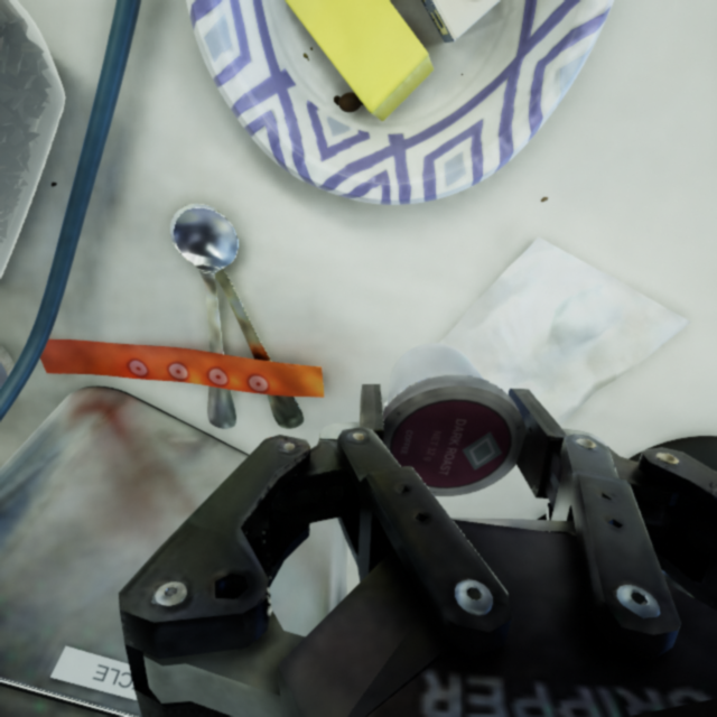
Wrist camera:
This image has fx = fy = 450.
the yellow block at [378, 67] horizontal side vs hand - left
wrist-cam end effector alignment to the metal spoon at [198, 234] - left: 0.117 m, then up: 0.058 m
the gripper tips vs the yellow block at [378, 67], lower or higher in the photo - lower
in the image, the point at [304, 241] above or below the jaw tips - above
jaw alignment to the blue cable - left: 0.126 m, then up: 0.135 m
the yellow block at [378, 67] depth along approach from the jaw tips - 0.053 m
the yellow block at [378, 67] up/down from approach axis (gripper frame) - up: 0.125 m
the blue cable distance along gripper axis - 0.055 m
